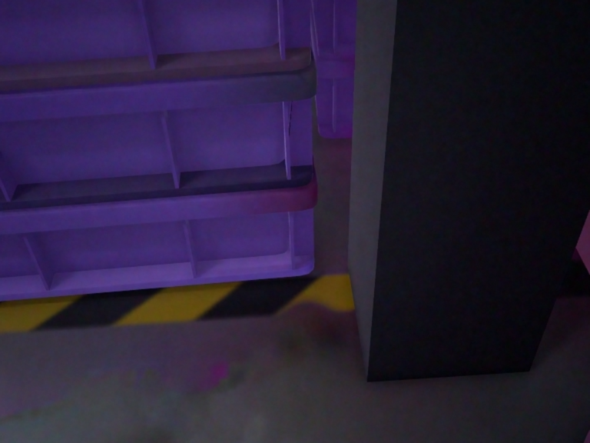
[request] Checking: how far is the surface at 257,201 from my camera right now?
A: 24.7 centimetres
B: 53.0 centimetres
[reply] B
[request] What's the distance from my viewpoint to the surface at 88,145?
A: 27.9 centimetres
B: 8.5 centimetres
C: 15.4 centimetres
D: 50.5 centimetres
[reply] D
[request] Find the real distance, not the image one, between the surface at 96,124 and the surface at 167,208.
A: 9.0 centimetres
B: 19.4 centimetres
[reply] A
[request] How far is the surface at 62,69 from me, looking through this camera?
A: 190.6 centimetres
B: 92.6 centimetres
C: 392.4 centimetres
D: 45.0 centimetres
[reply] D
